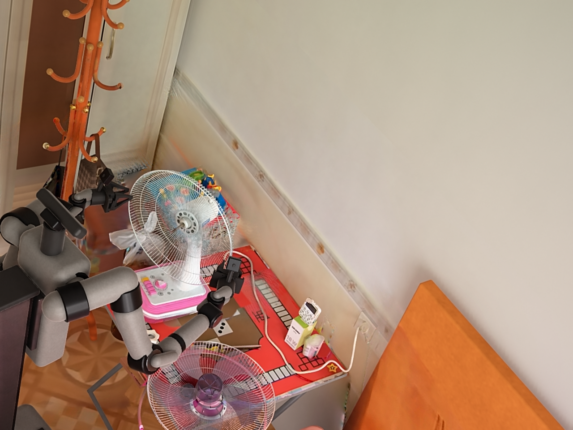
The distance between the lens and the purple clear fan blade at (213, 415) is 10 feet.
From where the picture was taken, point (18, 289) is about 8 feet away.
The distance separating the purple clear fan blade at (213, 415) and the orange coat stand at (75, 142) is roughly 4 feet.
